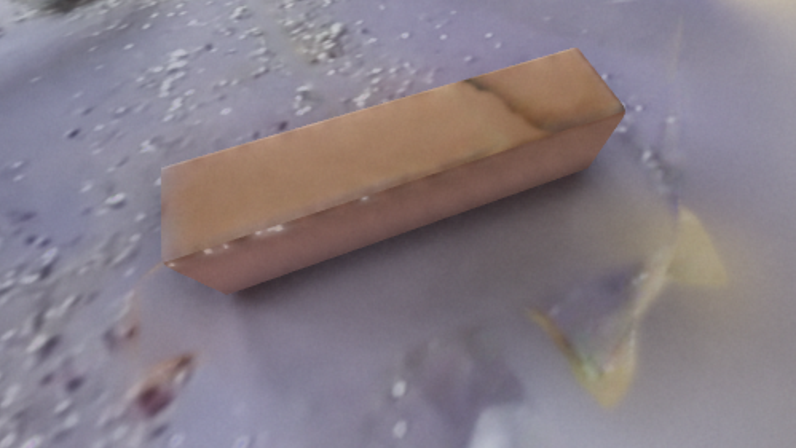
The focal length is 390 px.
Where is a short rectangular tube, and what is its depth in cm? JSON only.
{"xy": [460, 139], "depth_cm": 6.2}
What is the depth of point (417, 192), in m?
0.061
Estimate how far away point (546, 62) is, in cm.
7.0
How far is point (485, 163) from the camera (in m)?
0.061
